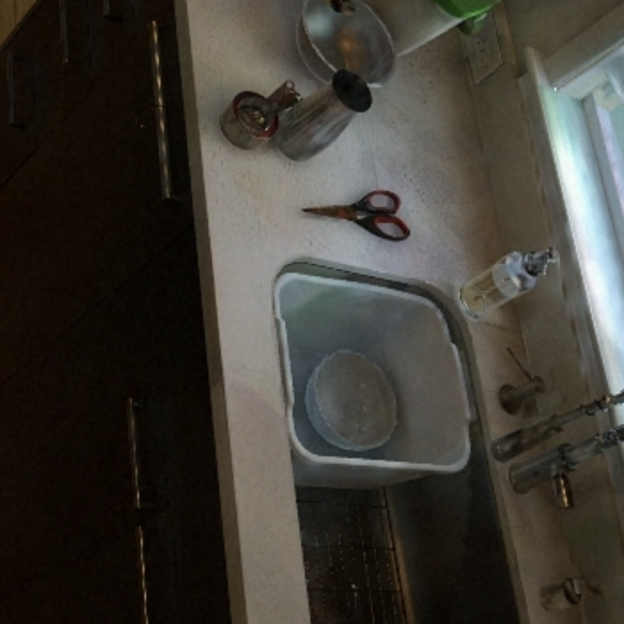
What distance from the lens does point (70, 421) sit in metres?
2.194

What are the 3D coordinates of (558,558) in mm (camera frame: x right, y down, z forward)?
(386, 386, 2055)

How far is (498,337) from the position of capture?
2.183 m

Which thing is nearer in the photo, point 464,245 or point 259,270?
point 259,270

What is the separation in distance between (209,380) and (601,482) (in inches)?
25.69

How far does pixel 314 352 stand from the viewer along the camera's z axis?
87.32 inches

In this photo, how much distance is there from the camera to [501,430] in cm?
209.6

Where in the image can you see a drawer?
(61, 95)

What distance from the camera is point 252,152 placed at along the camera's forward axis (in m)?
2.011

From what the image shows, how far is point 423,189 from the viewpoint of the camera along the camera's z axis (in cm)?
222.3

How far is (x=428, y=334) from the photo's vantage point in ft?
7.170

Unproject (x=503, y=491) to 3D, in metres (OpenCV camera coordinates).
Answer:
(0.299, 0.279, 2.042)

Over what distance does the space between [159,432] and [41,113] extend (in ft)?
2.751

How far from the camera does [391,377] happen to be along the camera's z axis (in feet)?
7.310

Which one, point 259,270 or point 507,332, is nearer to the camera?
point 259,270

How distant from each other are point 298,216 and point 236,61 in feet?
0.911

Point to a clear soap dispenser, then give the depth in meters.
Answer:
(516, 271), 2.071 meters

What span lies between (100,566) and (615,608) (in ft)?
2.581

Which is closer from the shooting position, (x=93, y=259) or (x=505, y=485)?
(x=505, y=485)
